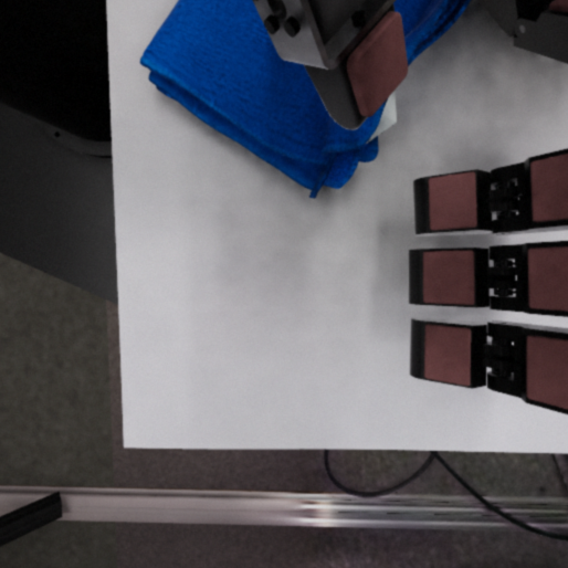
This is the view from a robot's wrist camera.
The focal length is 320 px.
Query: How far does pixel (490, 392) lie from the point of view of this shot?
(a) 42.9 cm
(b) 204.0 cm
(c) 19.6 cm
(d) 93.5 cm
Result: c
Query: What's the depth of pixel (280, 133) in this frame?
(a) 34.0 cm
(b) 71.2 cm
(c) 16.2 cm
Result: c
Query: Find which of pixel (502, 559) and pixel (259, 59) lies farther from the camera.
(a) pixel (259, 59)
(b) pixel (502, 559)
Result: b
Query: camera to pixel (397, 100) distance pls
(a) 11.1 cm
(b) 17.4 cm
Result: b
Query: Tell me the distance from the viewpoint to pixel (532, 190).
(a) 11.2 cm
(b) 22.9 cm
Result: a
Query: How far off is pixel (259, 59) from pixel (502, 559)?
(a) 129.6 cm
(b) 265.7 cm
(c) 380.4 cm
(d) 185.6 cm
Result: a
